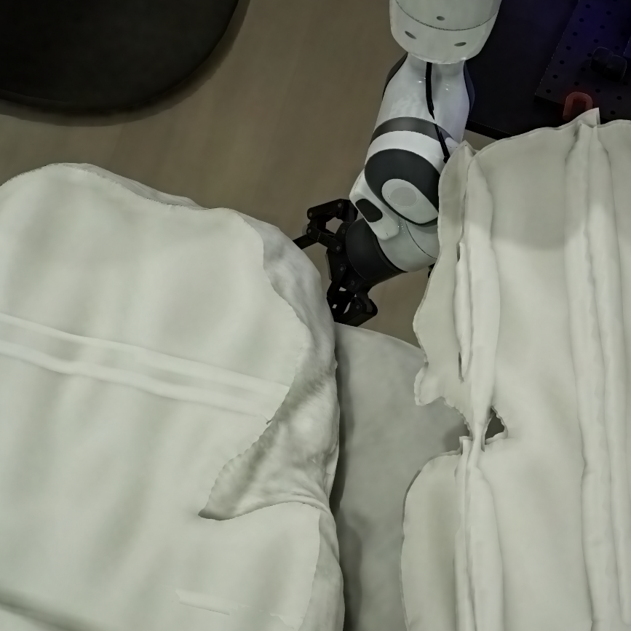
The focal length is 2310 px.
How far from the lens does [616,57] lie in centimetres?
266.1

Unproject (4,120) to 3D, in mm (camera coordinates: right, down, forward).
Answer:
(-481, -301, 3576)

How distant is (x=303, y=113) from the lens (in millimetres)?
3624

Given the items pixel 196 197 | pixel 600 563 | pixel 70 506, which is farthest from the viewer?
pixel 196 197

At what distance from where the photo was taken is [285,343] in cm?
241.9

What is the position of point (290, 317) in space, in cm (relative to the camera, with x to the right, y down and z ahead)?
(-2.7, 0.2, 244.2)

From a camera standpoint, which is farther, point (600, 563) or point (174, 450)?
point (174, 450)

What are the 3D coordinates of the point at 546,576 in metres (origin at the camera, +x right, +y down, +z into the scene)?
(0.214, 0.242, 2.139)

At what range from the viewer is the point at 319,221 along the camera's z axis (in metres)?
2.706

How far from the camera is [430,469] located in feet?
7.472

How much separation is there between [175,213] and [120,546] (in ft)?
1.387

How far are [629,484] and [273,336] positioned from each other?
43.6 centimetres

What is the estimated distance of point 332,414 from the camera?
2.414 metres

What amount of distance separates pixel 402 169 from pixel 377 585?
0.445 meters

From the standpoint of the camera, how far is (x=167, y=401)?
2.364 meters

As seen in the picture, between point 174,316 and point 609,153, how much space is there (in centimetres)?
48.7

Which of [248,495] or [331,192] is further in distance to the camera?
[331,192]

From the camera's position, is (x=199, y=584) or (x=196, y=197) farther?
(x=196, y=197)

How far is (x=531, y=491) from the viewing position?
2.193m

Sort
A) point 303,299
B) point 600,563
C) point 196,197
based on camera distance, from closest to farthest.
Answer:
point 600,563 < point 303,299 < point 196,197

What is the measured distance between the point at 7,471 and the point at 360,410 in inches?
15.87

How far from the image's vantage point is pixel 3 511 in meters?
2.276

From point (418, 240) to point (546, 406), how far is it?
0.368 m
